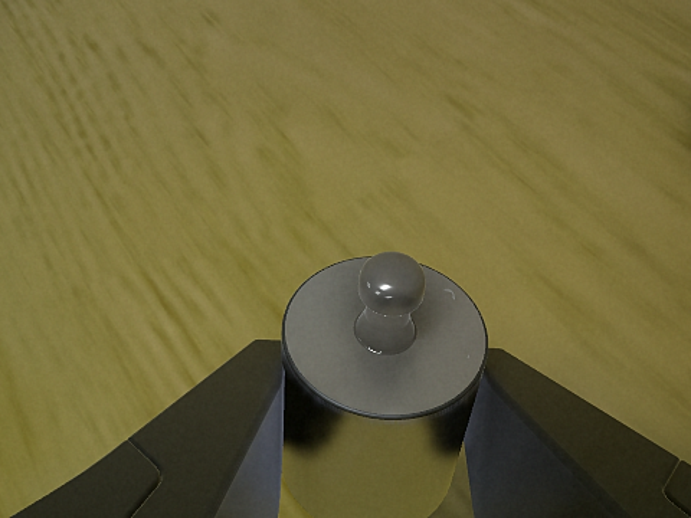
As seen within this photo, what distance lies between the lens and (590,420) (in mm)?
86

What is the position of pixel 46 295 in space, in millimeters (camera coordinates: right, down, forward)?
(-74, 9, 215)

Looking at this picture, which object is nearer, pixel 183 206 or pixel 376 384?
pixel 376 384

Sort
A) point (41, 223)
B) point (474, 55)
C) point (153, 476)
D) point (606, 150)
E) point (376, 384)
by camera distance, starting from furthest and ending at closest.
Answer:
point (41, 223), point (474, 55), point (606, 150), point (376, 384), point (153, 476)

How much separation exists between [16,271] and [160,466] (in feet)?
0.55

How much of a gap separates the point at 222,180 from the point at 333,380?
128 mm

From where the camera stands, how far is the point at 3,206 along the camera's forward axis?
0.770 feet

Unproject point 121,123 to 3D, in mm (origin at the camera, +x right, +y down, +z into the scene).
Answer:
(-60, -37, 235)

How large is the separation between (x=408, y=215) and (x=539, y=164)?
29 mm

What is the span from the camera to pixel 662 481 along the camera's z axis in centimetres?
7.4

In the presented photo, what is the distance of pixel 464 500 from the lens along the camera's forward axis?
160mm

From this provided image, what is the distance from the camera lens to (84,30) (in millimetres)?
258

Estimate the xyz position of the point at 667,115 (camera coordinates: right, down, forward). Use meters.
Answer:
(0.066, -0.029, 0.183)

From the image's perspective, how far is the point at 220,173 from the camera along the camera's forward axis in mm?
215

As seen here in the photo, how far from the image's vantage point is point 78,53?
0.25 meters

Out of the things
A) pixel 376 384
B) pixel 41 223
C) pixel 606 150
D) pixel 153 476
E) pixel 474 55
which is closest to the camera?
pixel 153 476

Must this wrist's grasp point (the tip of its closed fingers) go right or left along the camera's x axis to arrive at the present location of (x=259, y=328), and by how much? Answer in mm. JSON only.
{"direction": "left", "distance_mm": 20}

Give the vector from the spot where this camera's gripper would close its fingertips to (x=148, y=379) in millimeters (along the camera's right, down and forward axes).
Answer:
(-45, 11, 82)

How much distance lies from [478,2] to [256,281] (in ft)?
0.28

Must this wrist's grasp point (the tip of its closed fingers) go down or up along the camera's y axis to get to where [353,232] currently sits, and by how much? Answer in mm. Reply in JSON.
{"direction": "up", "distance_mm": 22}

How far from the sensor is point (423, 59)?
0.21 m

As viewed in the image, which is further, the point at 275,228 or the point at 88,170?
the point at 88,170

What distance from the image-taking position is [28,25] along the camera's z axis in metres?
0.27

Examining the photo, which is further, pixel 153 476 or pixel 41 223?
pixel 41 223

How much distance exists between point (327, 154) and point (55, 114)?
8.8 centimetres

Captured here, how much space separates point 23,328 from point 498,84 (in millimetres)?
127

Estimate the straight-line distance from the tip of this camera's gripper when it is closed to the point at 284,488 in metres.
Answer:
0.07
